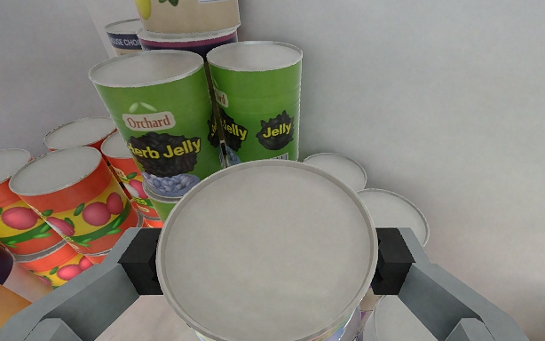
Is the point at (35, 299) more than 10 centimetres from where the picture was taken?

yes

What distance separates the point at (4, 170) from the point at (454, 191)? Roughly is fine. Say it as you would aloud.

forty-eight centimetres

How far back from the lens is the point at (469, 23)? Roughly is fine. Say it as you would aloud.

sixteen centimetres

Could you estimate how far the point at (225, 315) is from the camera? Roughly is fine. Say it as you would aloud.

seven centimetres

How far away from the viewer does the point at (174, 161) sit? Roughly is fine. Say it as you would aloud.

twenty-two centimetres

For the point at (44, 47) and the point at (4, 170), whose distance to the camera is larger?

the point at (44, 47)

Report the depth value at the point at (454, 191). Roughly is fine. Say it as you would aloud.

twenty-two centimetres

